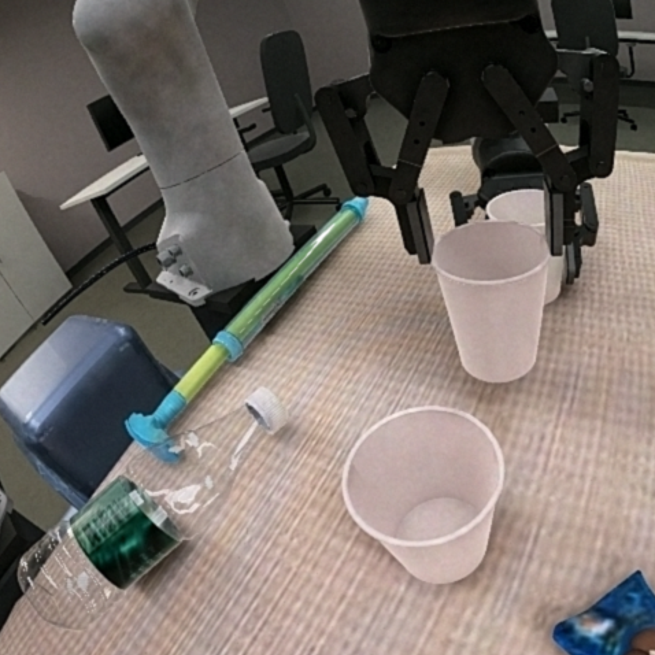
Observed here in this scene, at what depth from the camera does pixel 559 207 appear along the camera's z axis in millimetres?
181

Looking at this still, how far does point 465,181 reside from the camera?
577 mm

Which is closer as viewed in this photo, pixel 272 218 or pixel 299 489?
pixel 299 489

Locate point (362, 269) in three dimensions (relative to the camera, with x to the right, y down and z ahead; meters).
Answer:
(0.038, -0.063, 0.466)

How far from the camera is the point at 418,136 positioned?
17.6cm

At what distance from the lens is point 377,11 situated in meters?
0.136

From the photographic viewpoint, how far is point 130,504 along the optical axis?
0.226 m

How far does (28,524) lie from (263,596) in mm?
379

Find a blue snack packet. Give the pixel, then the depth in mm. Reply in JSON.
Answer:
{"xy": [631, 639], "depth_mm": 123}

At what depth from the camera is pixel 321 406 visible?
32.8cm

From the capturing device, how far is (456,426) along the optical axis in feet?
0.613

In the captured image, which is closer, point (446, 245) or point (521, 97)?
point (521, 97)

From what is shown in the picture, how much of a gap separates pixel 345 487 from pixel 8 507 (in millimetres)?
389

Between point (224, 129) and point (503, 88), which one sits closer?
point (503, 88)

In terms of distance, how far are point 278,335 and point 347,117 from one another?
264 millimetres

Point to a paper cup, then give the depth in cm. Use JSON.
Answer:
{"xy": [504, 319], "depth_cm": 21.2}

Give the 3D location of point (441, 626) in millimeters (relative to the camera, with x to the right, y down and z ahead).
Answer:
(56, 151, 177)

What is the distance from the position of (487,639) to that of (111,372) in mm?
483

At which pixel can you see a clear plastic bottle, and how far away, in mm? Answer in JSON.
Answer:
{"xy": [126, 517], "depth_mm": 222}

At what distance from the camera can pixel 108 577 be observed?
209 mm
